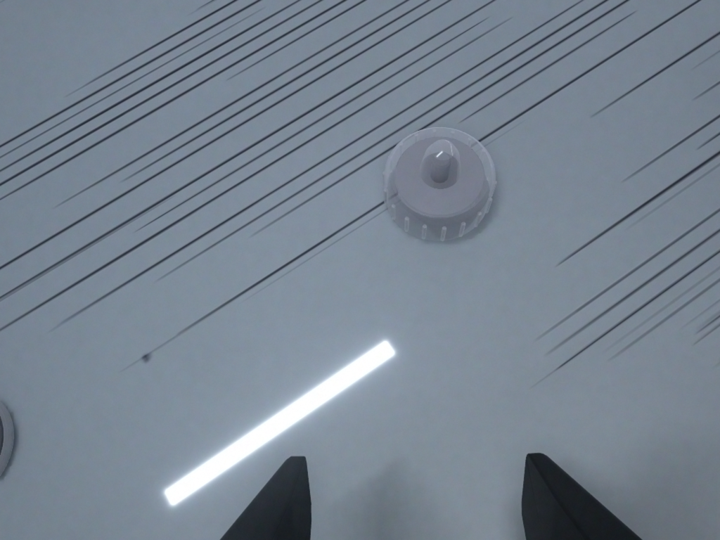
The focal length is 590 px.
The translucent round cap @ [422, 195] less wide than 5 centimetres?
Yep.

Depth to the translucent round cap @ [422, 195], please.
154 millimetres.

